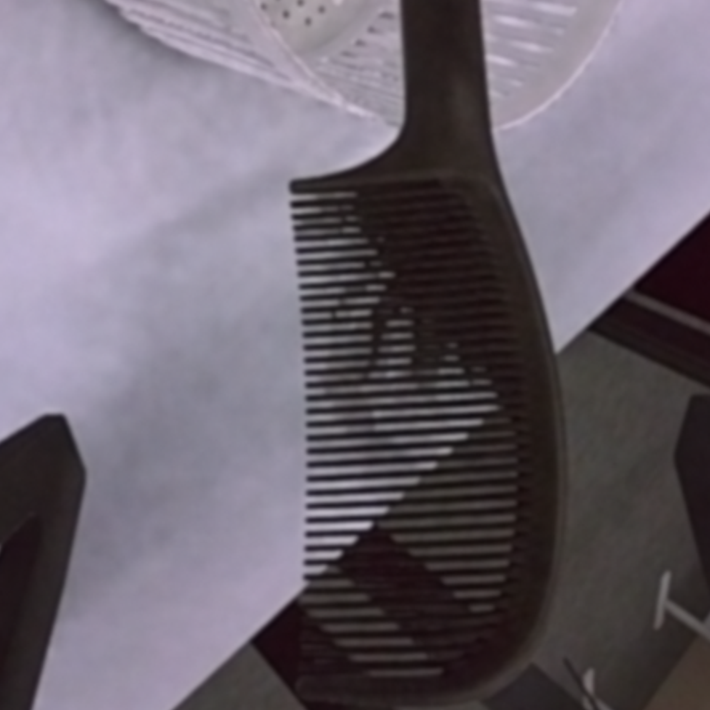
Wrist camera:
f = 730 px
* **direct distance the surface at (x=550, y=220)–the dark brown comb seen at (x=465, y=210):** 268 millimetres
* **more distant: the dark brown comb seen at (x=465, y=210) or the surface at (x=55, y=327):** the surface at (x=55, y=327)
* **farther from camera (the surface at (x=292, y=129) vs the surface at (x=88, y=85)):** the surface at (x=292, y=129)
